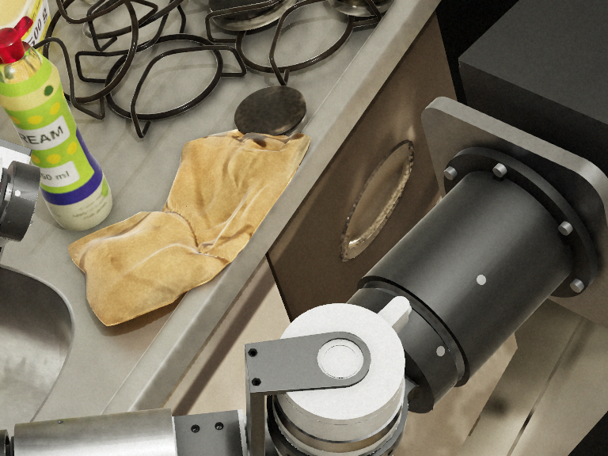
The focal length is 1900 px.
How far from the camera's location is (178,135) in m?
2.040

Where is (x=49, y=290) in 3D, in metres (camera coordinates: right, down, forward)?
(-0.259, 0.064, 1.934)

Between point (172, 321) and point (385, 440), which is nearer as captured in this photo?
point (385, 440)

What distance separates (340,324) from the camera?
144.1cm

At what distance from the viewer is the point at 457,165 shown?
5.201ft

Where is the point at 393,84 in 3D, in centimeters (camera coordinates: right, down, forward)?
(9.8, -15.8, 208.9)

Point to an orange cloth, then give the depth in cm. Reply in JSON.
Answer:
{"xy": [226, 175], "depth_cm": 195.1}

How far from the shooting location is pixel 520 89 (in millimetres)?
1535

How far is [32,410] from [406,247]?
2.028ft

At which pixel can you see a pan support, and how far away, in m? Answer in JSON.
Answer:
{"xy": [134, 115], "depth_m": 2.021}

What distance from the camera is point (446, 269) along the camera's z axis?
149.6cm

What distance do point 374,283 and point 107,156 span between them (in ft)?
1.932

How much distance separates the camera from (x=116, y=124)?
2.077 m

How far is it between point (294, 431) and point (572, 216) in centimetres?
28.5

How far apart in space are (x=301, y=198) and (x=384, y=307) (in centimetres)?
50.0

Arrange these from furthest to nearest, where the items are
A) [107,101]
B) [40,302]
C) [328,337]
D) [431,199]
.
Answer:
[431,199] → [107,101] → [40,302] → [328,337]

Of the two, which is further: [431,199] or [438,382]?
[431,199]

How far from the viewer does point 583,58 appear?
1537mm

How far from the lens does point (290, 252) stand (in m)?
1.975

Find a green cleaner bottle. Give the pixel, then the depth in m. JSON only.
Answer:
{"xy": [23, 95], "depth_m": 1.839}

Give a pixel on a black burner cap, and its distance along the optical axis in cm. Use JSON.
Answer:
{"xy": [272, 114], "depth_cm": 199.2}
